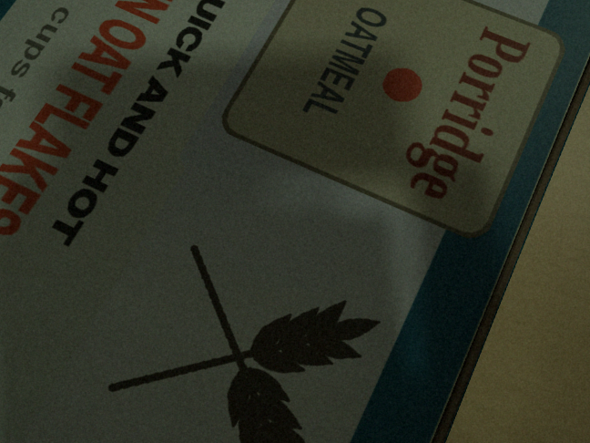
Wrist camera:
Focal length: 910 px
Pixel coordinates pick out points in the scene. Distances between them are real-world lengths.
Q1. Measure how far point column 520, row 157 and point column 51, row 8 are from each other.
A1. Roughly 153 millimeters

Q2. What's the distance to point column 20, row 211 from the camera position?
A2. Roughly 258 millimeters

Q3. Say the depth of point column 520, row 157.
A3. Roughly 269 millimeters

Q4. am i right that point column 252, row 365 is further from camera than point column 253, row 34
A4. No

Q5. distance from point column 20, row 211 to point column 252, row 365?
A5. Roughly 80 millimeters

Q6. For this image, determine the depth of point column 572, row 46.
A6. Roughly 284 millimeters

